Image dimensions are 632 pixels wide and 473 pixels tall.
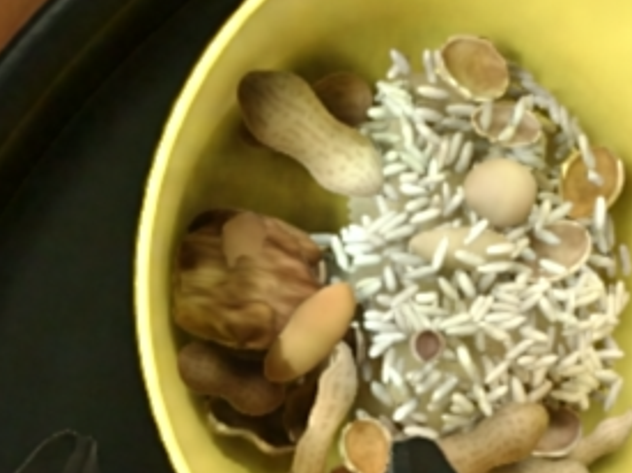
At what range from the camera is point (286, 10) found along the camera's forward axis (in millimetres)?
198

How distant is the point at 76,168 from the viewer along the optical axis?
8.71 inches

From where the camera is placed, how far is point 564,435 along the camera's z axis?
0.771 feet

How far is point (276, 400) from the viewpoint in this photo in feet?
0.713

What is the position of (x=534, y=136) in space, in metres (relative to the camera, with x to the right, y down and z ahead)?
(0.039, -0.018, 0.230)

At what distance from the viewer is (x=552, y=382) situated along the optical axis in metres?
0.236

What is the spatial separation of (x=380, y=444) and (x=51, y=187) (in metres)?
0.071

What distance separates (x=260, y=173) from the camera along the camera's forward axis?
228mm

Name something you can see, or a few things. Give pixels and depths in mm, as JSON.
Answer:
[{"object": "peanut shell", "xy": [341, 363], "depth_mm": 207}, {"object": "food scraps", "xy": [486, 281], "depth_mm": 224}]

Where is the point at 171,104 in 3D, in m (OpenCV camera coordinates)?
(-0.025, -0.023, 0.227)

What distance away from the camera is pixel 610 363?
24.2 cm

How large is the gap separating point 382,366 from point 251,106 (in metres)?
0.051

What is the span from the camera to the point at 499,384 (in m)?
0.227

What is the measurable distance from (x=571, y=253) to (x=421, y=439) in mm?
116

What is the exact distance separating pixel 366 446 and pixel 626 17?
8.5cm
